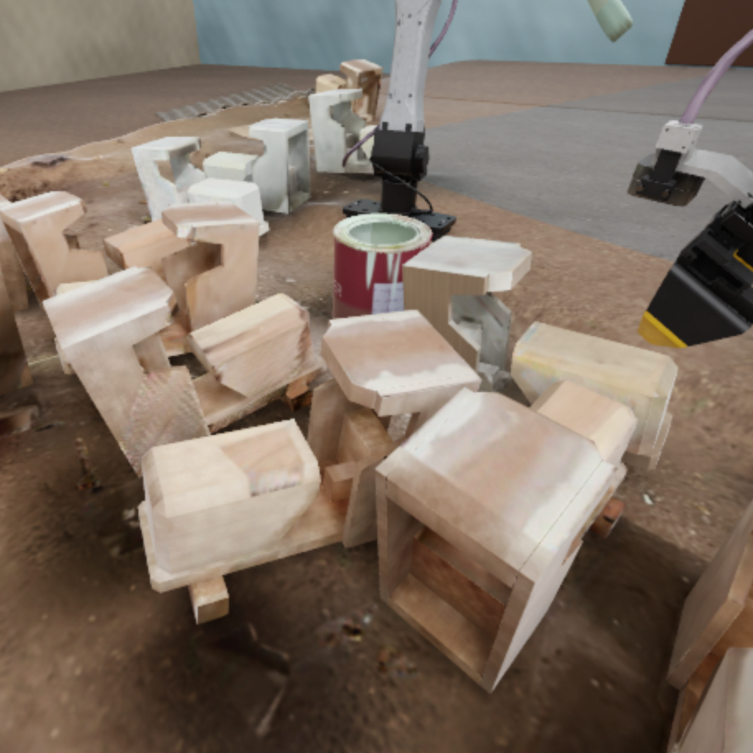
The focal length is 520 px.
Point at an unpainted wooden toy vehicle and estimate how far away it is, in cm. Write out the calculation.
Position in the image: (187, 505)
Edge pixels: (150, 574), (458, 354)
Size in the image = √((458 − 150)² + (574 − 354)²) = 379 px
Real size ≈ 28.1 cm
Depth = focal length × real size ÷ size in the image = 520 × 28.1 ÷ 379 = 38.6 cm
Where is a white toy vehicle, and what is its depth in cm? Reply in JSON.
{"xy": [282, 177], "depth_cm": 104.9}
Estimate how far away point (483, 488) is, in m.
0.28
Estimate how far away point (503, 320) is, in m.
0.57
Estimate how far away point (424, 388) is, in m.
0.36
